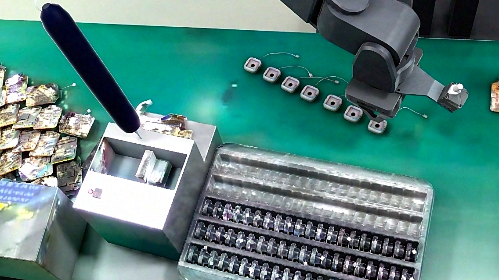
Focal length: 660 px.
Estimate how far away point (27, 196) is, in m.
0.90
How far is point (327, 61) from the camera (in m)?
1.07
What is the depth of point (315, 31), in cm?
201.0
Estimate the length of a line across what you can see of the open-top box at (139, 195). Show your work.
Physical size ≈ 20.4 cm
Endpoints: (121, 245), (170, 113)
Size in pixels = √((170 − 121)² + (245 − 113)²) = 141 px
